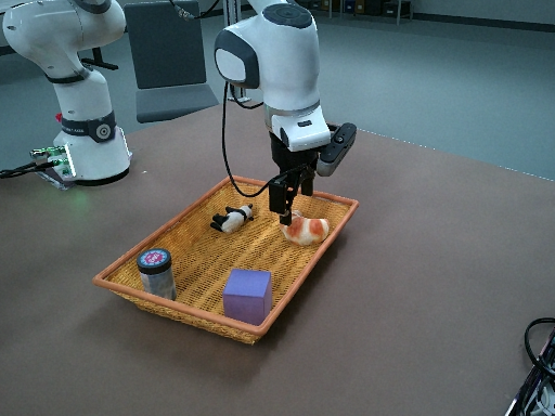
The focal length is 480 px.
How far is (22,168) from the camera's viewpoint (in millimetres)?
1133

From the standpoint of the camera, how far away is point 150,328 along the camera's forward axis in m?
0.729

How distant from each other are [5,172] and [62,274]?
438 mm

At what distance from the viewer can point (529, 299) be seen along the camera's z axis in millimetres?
765

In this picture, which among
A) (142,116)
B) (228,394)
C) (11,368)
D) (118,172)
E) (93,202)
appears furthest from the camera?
(142,116)

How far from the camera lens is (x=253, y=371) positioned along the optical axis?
0.655 meters

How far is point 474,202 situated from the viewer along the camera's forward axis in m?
1.036

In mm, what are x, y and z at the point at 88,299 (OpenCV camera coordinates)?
(-312, 151, 791)

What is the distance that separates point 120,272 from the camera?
755mm

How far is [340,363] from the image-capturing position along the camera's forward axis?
26.08 inches

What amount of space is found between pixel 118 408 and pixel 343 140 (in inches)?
19.28

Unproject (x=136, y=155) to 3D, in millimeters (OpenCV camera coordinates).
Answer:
(-382, -142, 1298)

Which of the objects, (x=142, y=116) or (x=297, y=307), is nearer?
(x=297, y=307)

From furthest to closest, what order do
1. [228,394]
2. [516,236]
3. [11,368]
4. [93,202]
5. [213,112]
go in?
[213,112] > [93,202] > [516,236] > [11,368] > [228,394]

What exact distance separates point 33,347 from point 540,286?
31.45 inches

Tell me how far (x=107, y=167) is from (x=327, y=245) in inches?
24.11

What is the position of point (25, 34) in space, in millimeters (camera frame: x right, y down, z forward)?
(-485, -335, 925)

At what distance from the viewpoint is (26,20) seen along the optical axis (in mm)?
921

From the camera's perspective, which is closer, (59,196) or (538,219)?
(538,219)

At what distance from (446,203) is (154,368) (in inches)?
27.20

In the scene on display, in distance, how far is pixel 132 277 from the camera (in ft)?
2.534

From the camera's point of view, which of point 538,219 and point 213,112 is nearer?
point 538,219

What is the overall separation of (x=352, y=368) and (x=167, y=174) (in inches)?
28.34
